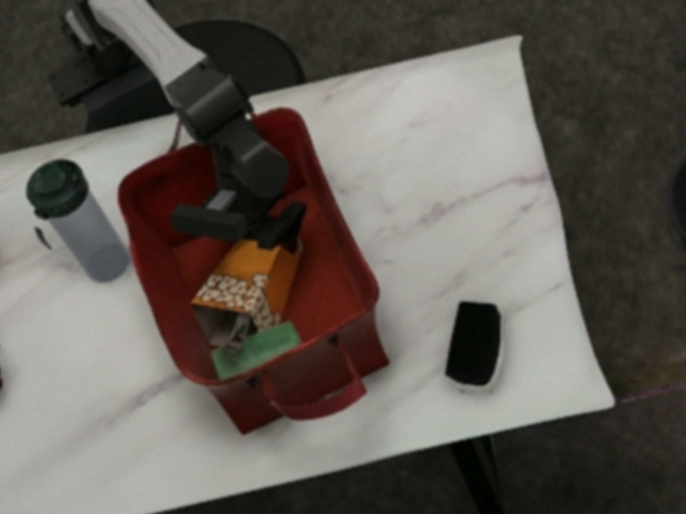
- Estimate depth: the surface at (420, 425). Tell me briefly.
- About 195 cm from the camera.
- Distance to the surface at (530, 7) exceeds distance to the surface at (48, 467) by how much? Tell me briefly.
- Around 119 cm deeper.
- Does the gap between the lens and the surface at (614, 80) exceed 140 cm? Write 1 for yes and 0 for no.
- 1
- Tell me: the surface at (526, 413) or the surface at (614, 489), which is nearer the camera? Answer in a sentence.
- The nearer one is the surface at (526, 413).
